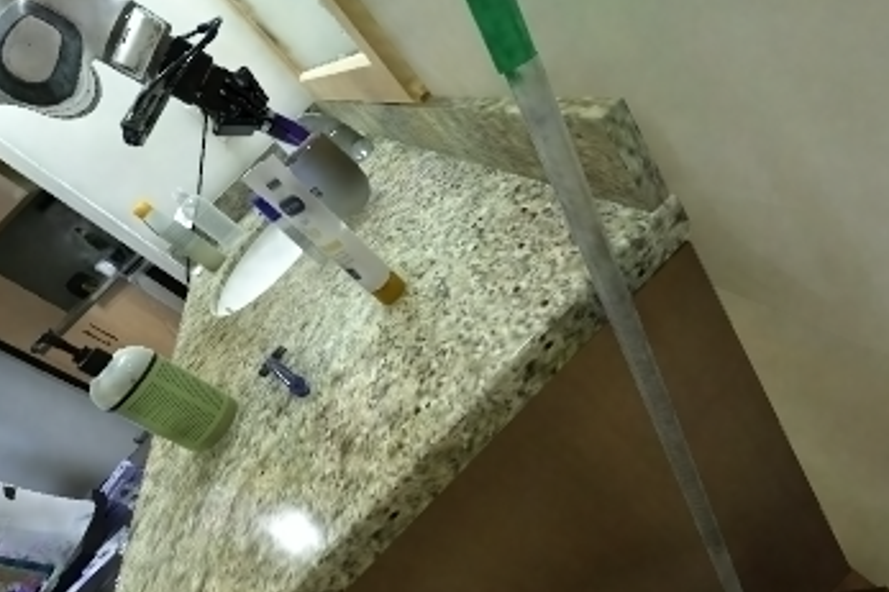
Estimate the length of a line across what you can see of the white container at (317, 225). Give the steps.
Real size ~ 14.1 cm
Edge pixels: (256, 166), (381, 286)
Size in the image = sqrt((381 - 256)**2 + (286 - 166)**2) = 173 px
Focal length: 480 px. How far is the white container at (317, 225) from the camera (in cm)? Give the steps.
Distance = focal length * real size / size in the image = 480 * 14.1 / 173 = 39.1 cm
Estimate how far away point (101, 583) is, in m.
0.665
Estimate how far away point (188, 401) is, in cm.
47.8
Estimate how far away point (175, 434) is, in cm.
47.9
